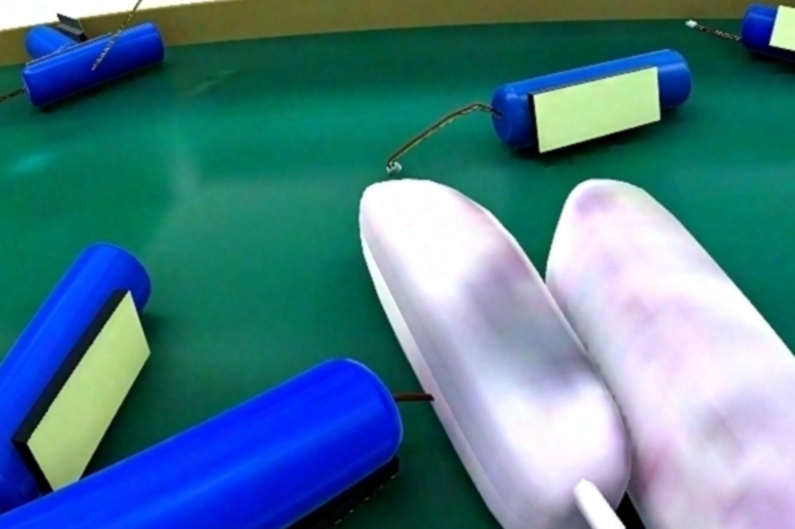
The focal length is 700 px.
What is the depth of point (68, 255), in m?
0.183
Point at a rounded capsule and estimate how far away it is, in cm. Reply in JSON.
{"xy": [563, 471], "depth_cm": 8.7}
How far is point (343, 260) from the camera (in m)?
0.171
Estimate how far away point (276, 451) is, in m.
0.089
